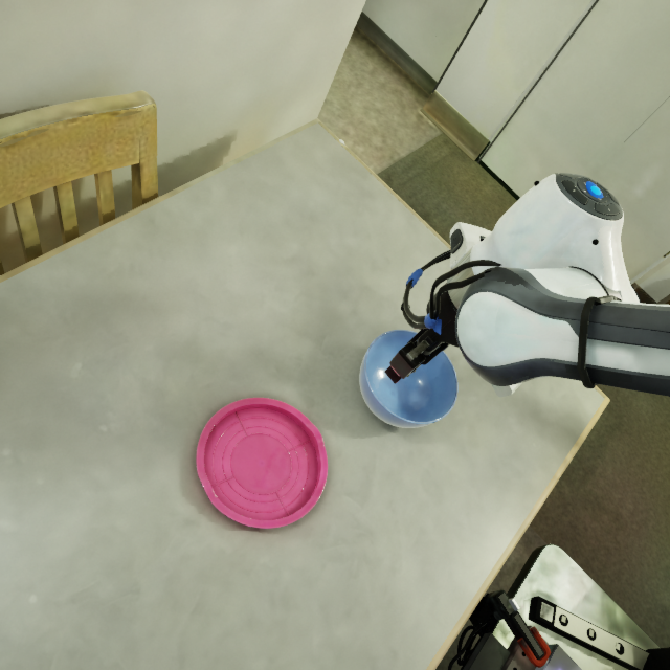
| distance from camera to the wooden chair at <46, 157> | 82 cm |
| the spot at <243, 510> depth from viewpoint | 78 cm |
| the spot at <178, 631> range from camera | 70 cm |
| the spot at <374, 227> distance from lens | 110 cm |
